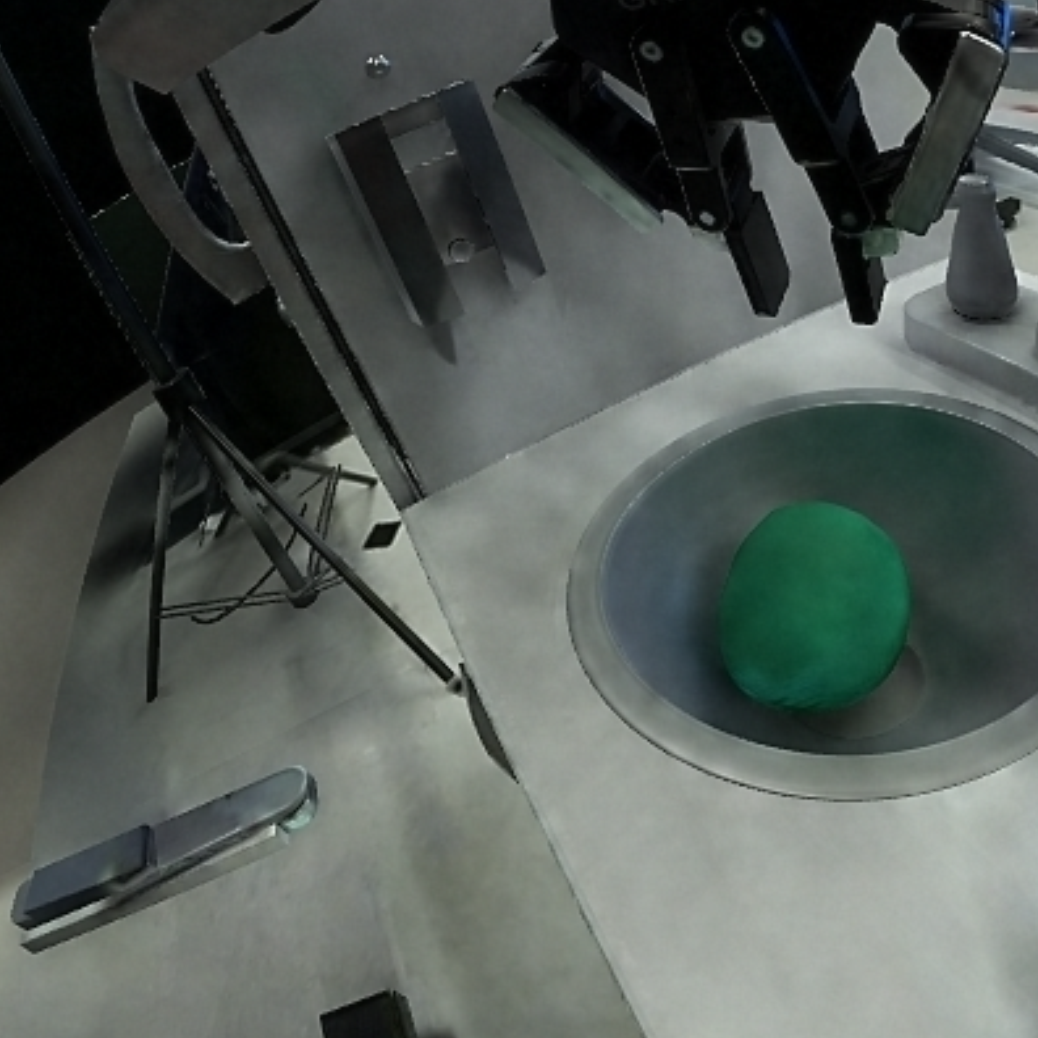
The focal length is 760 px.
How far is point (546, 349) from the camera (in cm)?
26.9
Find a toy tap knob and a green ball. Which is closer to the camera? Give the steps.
Toy tap knob: at (979, 263), depth ~ 21.9 cm
Green ball: at (850, 606), depth ~ 19.7 cm
Compare the depths: 19.7 < 21.9
Answer: green ball
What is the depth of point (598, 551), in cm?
22.8
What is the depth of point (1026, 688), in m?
0.188
